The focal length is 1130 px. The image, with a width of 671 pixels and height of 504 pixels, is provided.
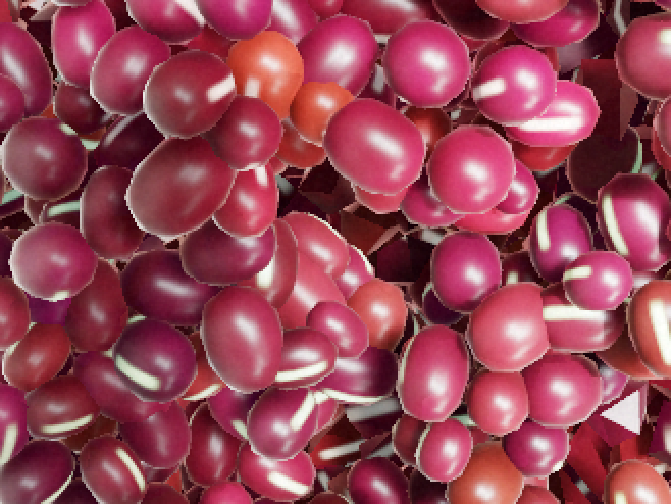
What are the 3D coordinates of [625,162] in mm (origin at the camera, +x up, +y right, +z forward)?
(8, 24, 95)

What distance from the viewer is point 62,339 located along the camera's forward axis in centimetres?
9.8

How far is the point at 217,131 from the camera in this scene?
83 mm

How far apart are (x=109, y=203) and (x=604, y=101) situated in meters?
0.041

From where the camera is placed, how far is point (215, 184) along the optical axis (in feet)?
0.275

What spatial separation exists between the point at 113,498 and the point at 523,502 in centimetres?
3.6

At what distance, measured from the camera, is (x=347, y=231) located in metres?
0.115

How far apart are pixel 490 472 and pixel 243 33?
43 mm

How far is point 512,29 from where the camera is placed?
0.288 feet

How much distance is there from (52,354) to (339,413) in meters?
0.035

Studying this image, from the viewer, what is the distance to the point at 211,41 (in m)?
0.087

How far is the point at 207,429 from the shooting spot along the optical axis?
10.9cm

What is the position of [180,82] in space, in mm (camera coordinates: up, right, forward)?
(12, -11, 79)

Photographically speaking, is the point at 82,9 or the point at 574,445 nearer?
the point at 82,9

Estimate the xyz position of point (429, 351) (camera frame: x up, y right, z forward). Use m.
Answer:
(-0.008, 0.008, 0.095)

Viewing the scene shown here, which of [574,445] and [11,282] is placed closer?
[11,282]

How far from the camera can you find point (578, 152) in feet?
0.315

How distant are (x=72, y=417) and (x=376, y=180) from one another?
0.113ft

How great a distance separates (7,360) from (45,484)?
11mm

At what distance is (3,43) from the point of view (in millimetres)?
95

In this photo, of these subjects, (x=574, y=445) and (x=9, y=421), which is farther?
(x=574, y=445)
